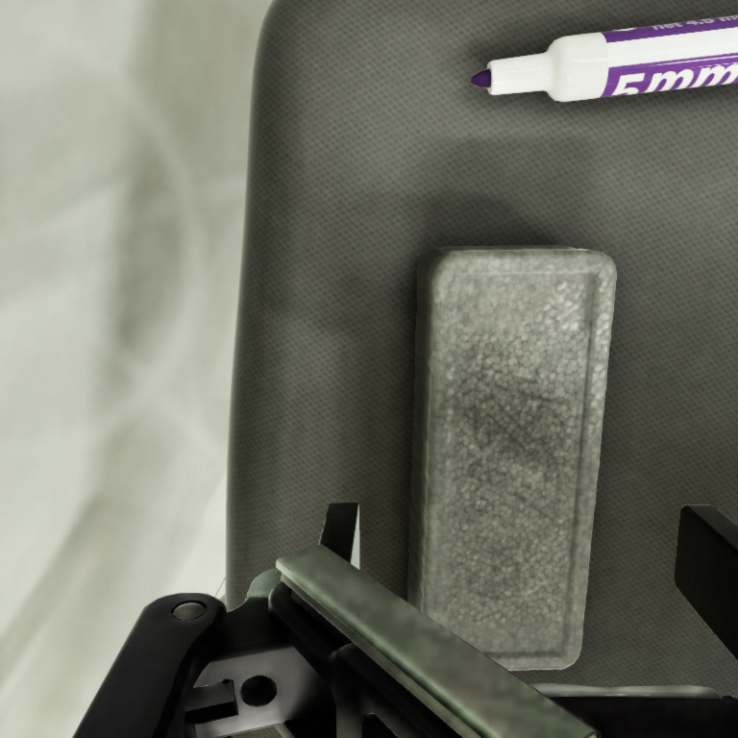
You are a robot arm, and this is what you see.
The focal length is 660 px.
**i need the depth for the surface at [94, 553]
Answer in m.**
0.368 m

**Camera-to-surface at [25, 255] range (m)?**
0.221 m

**Work out how far the surface at [94, 553] is from the gray eraser block at [530, 420]. Answer in m.**
0.284 m

**Let me know the depth of the gray eraser block at [530, 420]. Answer in m.**
0.185 m

